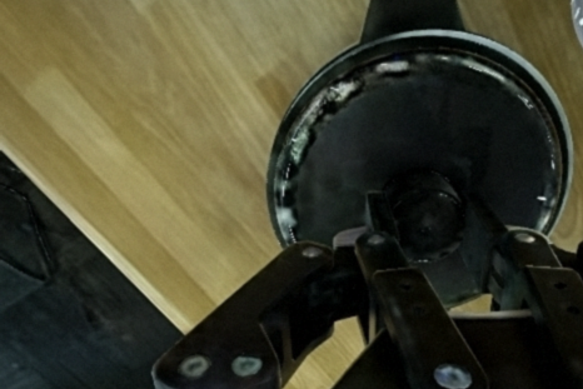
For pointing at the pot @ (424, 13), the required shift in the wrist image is up.
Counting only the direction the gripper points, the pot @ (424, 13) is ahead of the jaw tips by 0.022 m.
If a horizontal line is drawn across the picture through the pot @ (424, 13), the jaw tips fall below it.
